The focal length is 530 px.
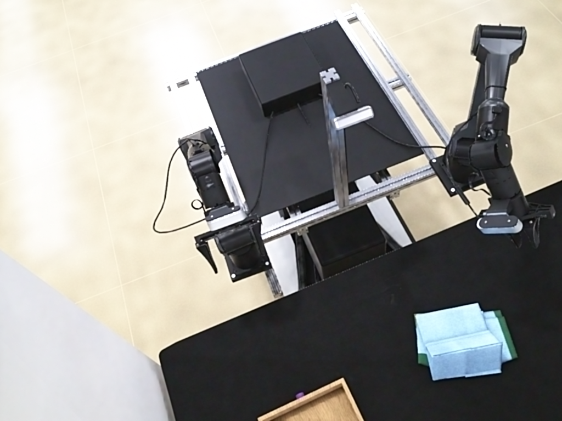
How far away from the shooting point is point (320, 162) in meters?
1.528

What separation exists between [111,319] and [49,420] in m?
1.504

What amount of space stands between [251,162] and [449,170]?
62.9 centimetres

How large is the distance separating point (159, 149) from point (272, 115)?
1129 mm

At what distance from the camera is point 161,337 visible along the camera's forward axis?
6.897 ft

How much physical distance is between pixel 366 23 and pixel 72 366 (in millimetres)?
1415

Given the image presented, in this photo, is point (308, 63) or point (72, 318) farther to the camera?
point (308, 63)

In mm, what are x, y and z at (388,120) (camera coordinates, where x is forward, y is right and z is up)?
(1567, 318, 266)

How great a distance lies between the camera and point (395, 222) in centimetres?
196.3

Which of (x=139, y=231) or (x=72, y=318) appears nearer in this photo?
(x=72, y=318)

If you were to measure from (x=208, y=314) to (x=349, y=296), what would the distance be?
951 millimetres

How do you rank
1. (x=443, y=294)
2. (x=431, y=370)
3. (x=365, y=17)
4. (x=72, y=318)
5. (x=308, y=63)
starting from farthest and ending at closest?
(x=365, y=17), (x=308, y=63), (x=443, y=294), (x=431, y=370), (x=72, y=318)

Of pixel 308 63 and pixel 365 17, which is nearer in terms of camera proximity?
pixel 308 63

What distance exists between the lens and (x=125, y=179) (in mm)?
2535

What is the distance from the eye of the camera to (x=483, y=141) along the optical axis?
995 mm

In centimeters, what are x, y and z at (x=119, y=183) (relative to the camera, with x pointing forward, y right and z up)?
(252.7, -77.4, 12.7)

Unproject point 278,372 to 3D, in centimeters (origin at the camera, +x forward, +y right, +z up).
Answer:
(124.8, -0.6, -38.3)

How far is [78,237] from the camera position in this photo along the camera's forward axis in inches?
94.78

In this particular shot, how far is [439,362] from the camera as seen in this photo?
1.146 m

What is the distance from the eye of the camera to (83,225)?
2436mm

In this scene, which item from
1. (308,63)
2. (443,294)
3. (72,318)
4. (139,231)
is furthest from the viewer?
(139,231)

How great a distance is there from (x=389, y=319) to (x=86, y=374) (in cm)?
69.9

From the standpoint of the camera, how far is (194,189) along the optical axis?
2.445m
